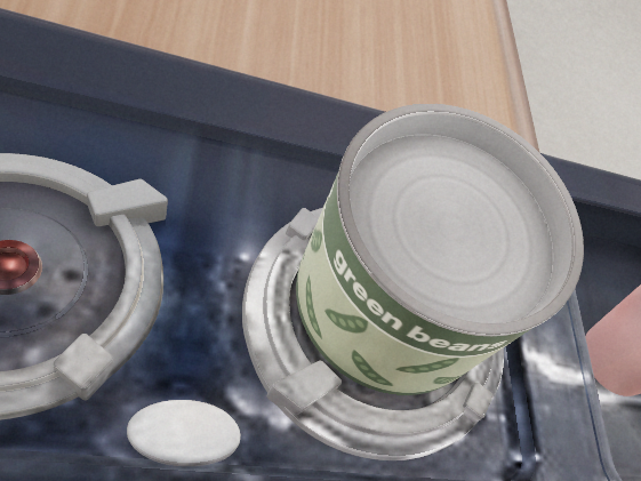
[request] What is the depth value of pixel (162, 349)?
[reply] The depth is 16.7 cm.
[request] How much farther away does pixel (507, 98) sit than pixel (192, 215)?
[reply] 14.6 cm behind.
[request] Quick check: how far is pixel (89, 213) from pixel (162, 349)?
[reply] Best guess: 4.5 cm.
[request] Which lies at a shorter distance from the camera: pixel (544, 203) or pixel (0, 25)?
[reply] Pixel (544, 203) is the nearer one.
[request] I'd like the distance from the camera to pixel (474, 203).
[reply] Pixel (474, 203) sits about 15.3 cm away.
